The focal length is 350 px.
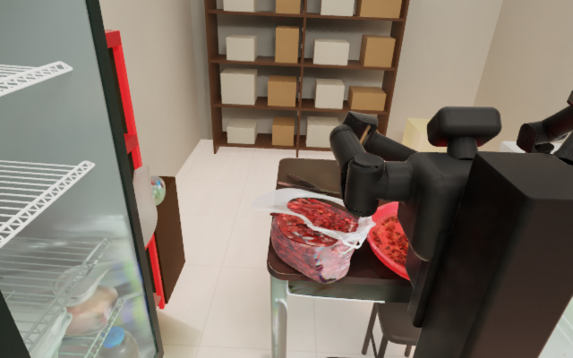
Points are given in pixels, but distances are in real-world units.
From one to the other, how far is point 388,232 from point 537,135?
60.9 cm

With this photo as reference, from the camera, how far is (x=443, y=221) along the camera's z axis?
0.751 metres

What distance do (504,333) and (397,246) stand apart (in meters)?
0.697

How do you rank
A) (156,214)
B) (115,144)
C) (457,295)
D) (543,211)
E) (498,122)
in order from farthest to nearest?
(156,214) > (115,144) > (498,122) > (457,295) > (543,211)

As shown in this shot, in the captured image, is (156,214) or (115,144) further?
(156,214)

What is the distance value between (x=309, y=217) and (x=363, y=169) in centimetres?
50.4

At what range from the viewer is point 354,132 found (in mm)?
1097

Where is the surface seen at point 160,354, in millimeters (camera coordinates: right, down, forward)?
(-512, 716, 1439)

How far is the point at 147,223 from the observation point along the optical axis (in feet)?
4.882

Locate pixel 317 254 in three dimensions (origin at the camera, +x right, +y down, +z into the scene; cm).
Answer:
(9.9, 24.2, 112.9)

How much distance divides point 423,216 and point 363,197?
145 millimetres

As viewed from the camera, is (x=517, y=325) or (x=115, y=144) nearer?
(x=517, y=325)

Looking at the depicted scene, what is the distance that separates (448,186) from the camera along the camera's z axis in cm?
73.0

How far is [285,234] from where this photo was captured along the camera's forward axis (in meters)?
1.190

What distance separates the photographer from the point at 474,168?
0.667 m

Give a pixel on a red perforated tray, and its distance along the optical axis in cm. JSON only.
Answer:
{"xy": [382, 213], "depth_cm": 149.1}

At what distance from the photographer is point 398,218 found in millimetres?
933

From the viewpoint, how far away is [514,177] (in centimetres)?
57.3
